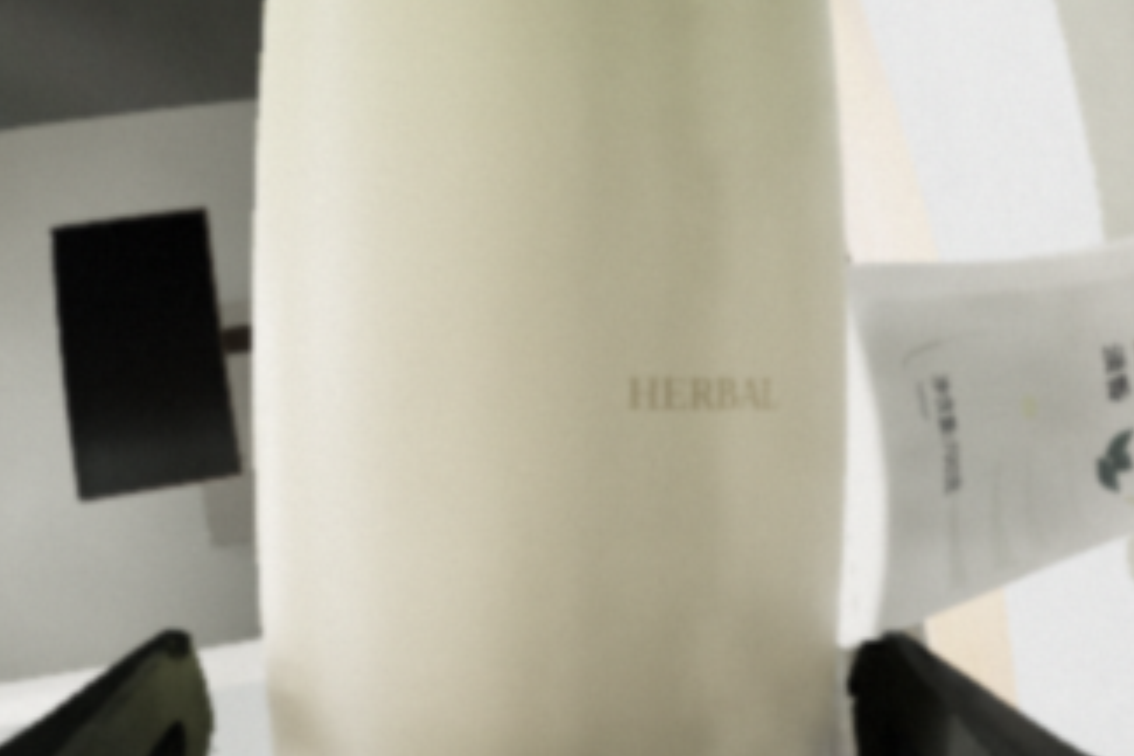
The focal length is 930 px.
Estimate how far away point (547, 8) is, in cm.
8.3
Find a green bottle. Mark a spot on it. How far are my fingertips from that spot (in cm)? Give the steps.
Where the fingertips would meet: at (534, 671), depth ≈ 12.0 cm
Green bottle: at (502, 624), depth ≈ 8.8 cm
Forward = object depth - fingertip depth = 8.8 - 12.0 = -3.2 cm
Right of the fingertips ≈ -0.4 cm
Down from the fingertips ≈ -1.2 cm
Straight-line distance = sqrt(forward^2 + right^2 + down^2) = sqrt((-3.2)^2 + (-0.4)^2 + (-1.2)^2) = 3.4 cm
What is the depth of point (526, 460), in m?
0.086
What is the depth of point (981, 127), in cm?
40.0
